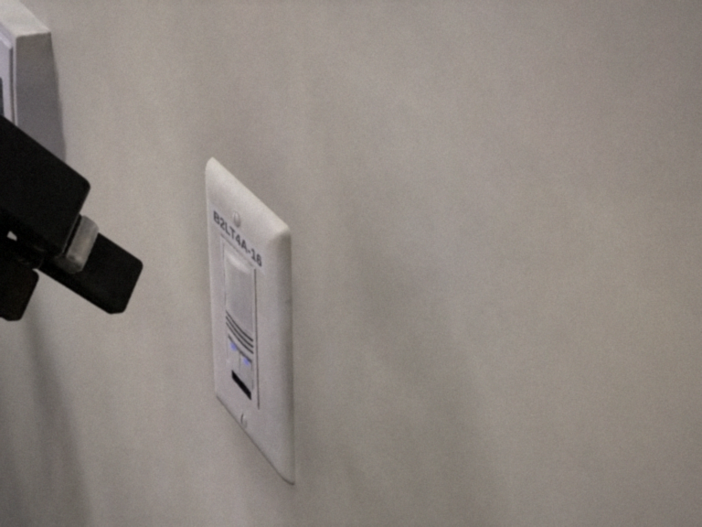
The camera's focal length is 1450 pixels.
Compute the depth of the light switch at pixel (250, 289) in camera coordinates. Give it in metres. 0.588
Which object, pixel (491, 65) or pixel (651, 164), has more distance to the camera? pixel (491, 65)
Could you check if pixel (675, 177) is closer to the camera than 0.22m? No
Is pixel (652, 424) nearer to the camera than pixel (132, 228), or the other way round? pixel (652, 424)
